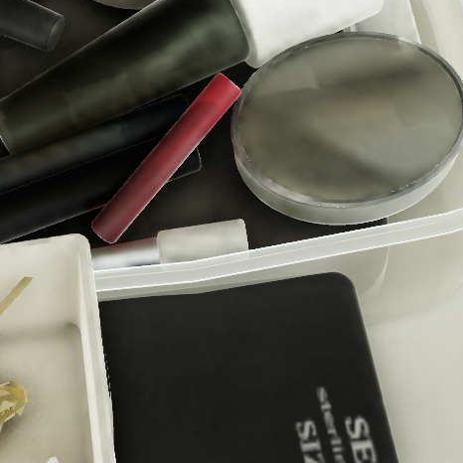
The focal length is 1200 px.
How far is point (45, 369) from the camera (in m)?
0.251
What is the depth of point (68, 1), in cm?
34.3
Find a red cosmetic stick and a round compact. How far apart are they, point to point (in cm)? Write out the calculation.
Red cosmetic stick: pixel (205, 111), depth ≈ 28.8 cm
Round compact: pixel (355, 107), depth ≈ 29.3 cm
Gap across the image ≈ 3.7 cm
Depth gap = 29.3 - 28.8 = 0.5 cm
Total distance = √(gap across the image² + depth gap²) = √(3.7² + 0.5²) = 3.7 cm
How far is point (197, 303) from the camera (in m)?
0.264
